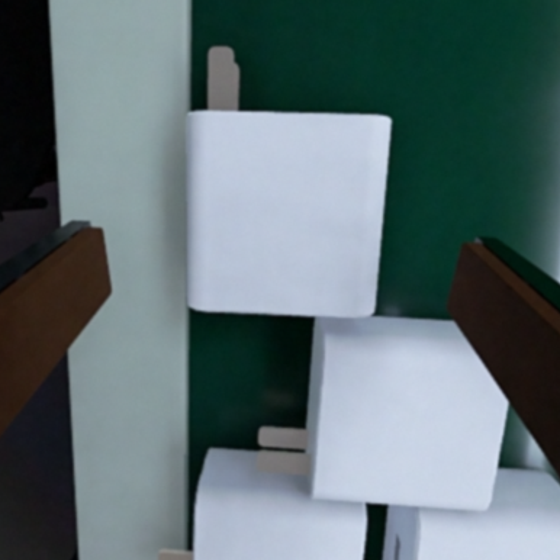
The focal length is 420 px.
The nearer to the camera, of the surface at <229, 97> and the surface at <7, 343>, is the surface at <7, 343>.
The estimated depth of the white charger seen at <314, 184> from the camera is 101mm.
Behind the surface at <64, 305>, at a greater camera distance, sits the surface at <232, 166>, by 32mm.
